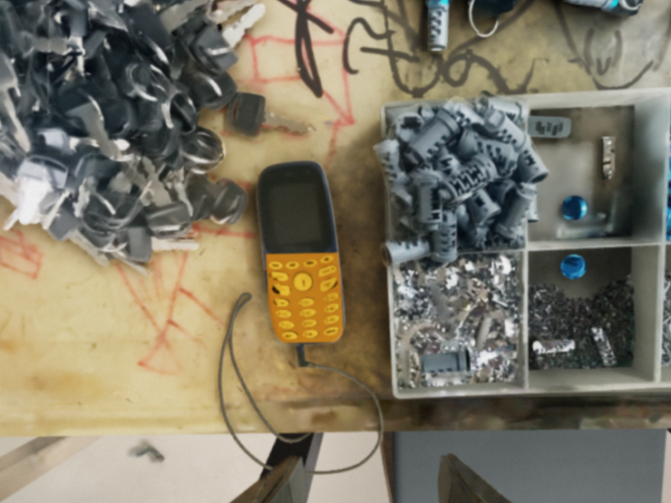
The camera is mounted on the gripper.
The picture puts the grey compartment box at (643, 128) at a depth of 32.8 cm.
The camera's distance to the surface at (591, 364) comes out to 35.0 cm.
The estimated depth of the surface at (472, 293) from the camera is 33.3 cm.
